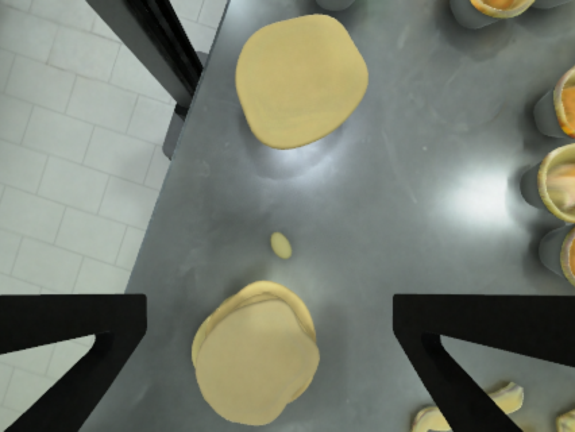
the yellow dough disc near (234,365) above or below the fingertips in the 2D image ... Below.
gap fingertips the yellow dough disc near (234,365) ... 3 inches.
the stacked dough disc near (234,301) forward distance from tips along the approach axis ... 2 inches.
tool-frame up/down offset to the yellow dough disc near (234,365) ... Down 2 inches.
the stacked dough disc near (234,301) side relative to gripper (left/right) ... Left.
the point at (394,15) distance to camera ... 6 inches.
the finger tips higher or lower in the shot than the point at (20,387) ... Higher.
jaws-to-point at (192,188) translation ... Left 2 inches, then up 2 inches, then forward 3 inches.
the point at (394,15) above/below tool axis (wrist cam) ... Up 7 inches.
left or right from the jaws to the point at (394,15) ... Right.
